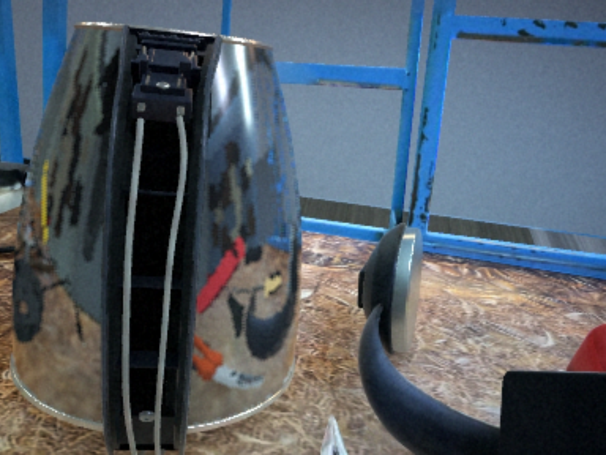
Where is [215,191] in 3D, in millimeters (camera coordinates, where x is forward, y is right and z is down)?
(256, -39, -16)

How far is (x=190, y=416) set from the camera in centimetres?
27.1

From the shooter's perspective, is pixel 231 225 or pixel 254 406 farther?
pixel 254 406

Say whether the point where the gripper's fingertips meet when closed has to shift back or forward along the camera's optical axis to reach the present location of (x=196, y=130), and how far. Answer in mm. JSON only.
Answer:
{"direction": "forward", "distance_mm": 123}

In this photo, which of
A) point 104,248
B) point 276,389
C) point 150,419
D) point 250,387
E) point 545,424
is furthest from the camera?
point 276,389

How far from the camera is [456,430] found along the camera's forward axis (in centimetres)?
27.1

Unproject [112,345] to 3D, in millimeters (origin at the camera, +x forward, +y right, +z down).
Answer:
(207, -70, 43)

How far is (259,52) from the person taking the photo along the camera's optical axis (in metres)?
0.28

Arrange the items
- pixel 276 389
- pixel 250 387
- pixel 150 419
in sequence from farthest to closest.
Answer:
pixel 276 389 > pixel 250 387 > pixel 150 419

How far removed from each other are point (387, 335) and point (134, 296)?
205 mm

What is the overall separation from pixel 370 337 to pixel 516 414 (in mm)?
264

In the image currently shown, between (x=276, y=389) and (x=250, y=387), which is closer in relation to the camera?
(x=250, y=387)

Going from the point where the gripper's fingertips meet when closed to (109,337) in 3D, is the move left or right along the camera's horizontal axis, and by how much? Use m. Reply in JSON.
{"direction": "left", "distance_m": 0.058}

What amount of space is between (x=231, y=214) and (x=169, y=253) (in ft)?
0.23

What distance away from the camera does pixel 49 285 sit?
0.849 ft

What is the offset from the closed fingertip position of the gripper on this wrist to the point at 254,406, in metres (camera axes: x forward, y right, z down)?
(0.215, -0.013, 0.065)

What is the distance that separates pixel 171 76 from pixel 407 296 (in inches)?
8.65

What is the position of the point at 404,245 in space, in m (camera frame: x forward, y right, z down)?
(0.379, 0.067, 0.012)

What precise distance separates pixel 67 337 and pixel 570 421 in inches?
9.50

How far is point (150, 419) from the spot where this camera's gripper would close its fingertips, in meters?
0.17

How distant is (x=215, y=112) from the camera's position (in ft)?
0.84

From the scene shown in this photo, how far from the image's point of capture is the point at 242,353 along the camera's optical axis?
277 millimetres

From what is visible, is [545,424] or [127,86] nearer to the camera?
[545,424]

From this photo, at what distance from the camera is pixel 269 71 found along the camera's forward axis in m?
0.28

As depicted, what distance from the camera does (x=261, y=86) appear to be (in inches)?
10.83

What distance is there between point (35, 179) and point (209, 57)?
0.348ft

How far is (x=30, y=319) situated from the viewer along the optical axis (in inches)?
10.62
